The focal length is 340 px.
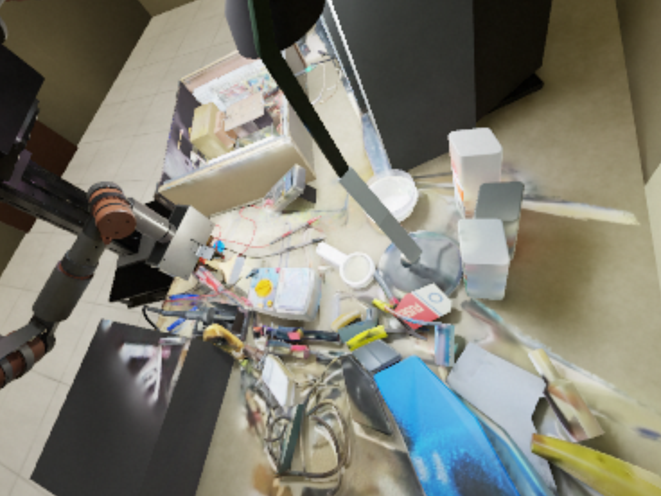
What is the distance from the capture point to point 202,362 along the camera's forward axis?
25.41 inches

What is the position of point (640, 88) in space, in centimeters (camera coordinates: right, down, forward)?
(56.3, -28.9, 63.0)

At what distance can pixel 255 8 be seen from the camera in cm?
32.9

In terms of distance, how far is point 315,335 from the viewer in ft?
2.15

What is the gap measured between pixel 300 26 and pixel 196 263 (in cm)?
54.4

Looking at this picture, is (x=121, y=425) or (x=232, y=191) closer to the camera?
(x=121, y=425)

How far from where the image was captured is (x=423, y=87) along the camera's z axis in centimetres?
58.2

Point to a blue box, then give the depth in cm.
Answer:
[442,439], 50.7 cm

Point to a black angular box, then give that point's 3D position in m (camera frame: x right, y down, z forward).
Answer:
[144, 439], at (-0.311, 0.321, 0.570)

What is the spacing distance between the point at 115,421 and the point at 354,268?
1.698 feet

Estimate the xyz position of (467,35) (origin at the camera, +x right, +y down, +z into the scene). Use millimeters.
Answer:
(209, -323, 523)

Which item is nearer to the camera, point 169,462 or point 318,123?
point 318,123

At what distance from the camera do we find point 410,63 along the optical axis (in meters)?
0.54

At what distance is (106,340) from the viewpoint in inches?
27.66

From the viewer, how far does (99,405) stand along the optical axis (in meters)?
0.64

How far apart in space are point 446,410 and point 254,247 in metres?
0.54

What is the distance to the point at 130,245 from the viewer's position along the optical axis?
4.600ft

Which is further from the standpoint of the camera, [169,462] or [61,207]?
[61,207]

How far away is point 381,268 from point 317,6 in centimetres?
43.6
